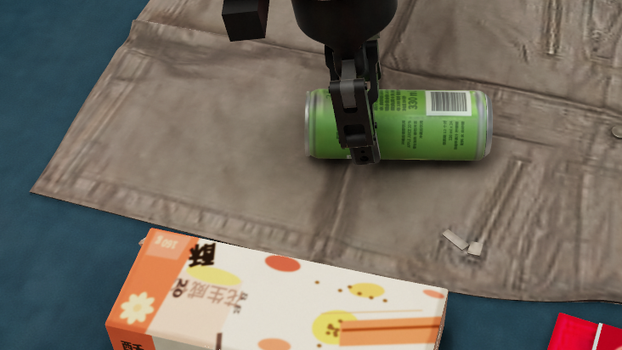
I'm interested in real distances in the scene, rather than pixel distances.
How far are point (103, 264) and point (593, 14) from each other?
505mm

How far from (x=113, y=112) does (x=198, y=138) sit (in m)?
0.083

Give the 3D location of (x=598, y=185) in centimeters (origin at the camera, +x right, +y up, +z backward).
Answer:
(23.1, -0.9, -80.4)

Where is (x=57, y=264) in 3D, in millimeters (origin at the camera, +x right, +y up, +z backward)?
(-196, -69, -774)

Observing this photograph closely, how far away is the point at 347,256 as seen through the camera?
76.7cm

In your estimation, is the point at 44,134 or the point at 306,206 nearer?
the point at 306,206

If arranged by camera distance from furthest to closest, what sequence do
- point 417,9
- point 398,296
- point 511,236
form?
point 417,9
point 511,236
point 398,296

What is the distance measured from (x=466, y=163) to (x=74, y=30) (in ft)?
1.297

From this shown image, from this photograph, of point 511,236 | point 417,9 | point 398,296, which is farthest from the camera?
point 417,9

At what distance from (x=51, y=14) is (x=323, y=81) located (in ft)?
0.923

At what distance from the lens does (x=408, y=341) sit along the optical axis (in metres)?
0.667

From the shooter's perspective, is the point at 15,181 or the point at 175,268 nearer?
the point at 175,268

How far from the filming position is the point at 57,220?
31.58 inches

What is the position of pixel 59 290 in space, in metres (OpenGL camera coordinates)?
(-0.190, -0.087, -0.759)

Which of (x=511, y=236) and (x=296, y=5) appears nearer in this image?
(x=296, y=5)

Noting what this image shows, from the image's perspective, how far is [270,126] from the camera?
2.815 feet

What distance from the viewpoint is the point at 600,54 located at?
90.2 centimetres

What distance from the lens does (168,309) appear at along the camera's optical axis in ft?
2.259

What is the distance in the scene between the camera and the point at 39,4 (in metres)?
0.976

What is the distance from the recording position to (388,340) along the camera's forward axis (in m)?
0.668

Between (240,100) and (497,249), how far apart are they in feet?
0.864

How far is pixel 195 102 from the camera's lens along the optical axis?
879mm

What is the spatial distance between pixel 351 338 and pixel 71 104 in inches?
14.37
